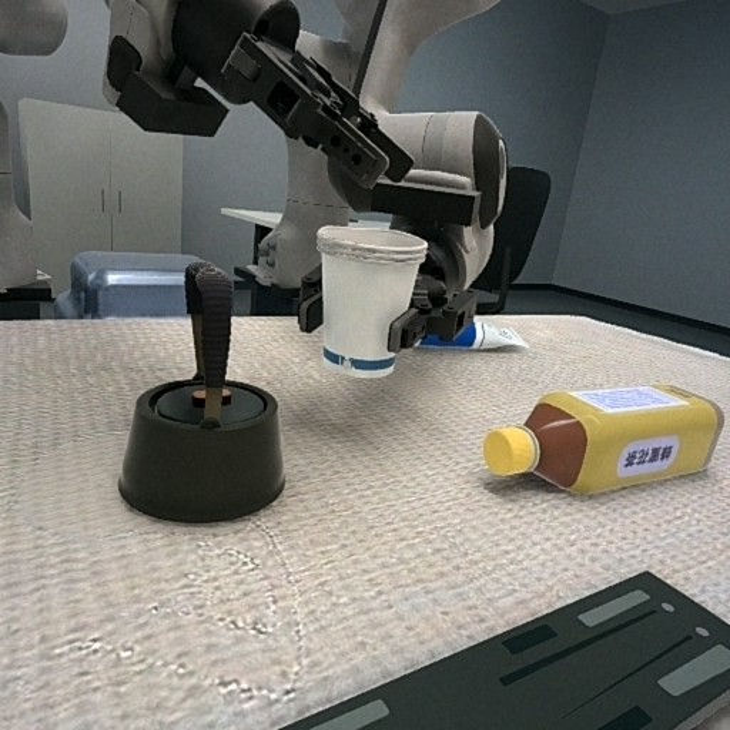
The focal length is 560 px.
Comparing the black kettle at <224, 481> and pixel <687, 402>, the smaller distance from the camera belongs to the black kettle at <224, 481>.
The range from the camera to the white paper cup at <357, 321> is 37.9 centimetres.
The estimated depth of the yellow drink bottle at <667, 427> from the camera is 40.2 centimetres.
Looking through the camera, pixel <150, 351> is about 56.9 centimetres away.
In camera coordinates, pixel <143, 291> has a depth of 82.4 centimetres.
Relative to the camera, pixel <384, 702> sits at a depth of 19.2 centimetres.
